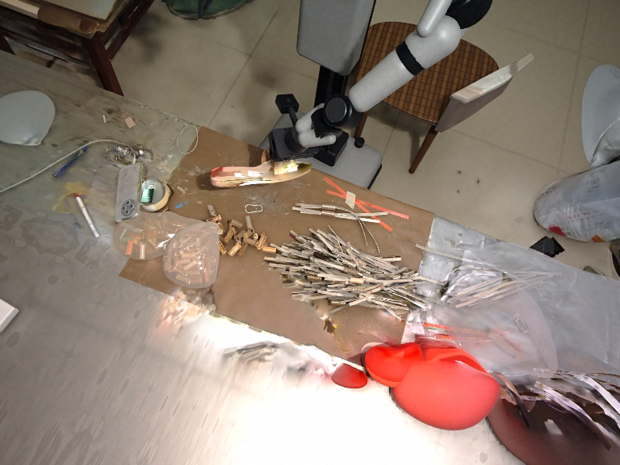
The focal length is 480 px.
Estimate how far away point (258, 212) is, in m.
1.25
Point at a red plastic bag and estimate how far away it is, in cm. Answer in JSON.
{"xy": [422, 374], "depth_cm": 103.9}
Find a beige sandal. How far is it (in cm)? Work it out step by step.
Pixel: (299, 169)
Edge pixels: (211, 171), (308, 162)
Span in pixels = √((308 - 211)² + (171 - 162)²) = 97 px
Real span ≈ 24.2 cm
Distance = focal length × real span / span in pixels = 480 × 24.2 / 97 = 119.8 cm
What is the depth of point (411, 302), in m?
1.19
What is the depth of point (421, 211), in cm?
130.0
